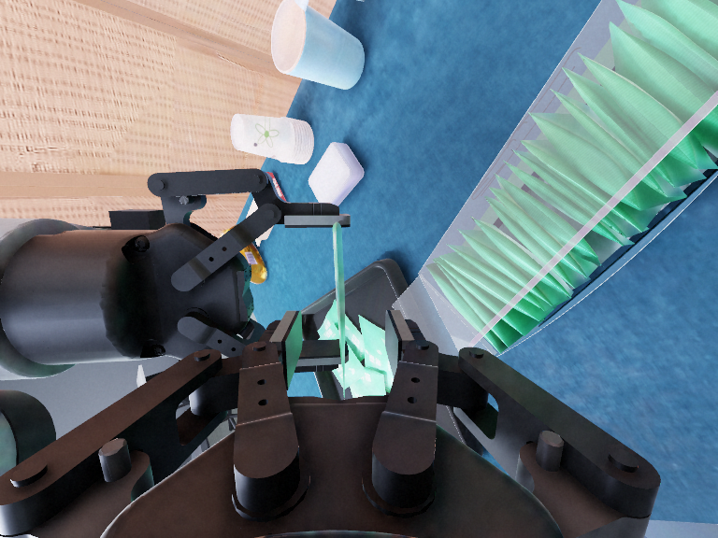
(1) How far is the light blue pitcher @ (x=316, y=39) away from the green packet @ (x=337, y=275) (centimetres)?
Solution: Approximately 34.7 cm.
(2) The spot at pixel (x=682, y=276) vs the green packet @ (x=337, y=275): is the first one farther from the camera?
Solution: Yes.
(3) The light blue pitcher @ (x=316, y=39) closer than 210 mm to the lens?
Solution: No.
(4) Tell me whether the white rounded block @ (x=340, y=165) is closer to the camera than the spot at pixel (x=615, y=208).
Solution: No.
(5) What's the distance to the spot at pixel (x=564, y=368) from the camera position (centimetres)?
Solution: Approximately 29.5 cm.
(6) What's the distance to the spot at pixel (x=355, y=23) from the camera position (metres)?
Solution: Approximately 0.414 m.
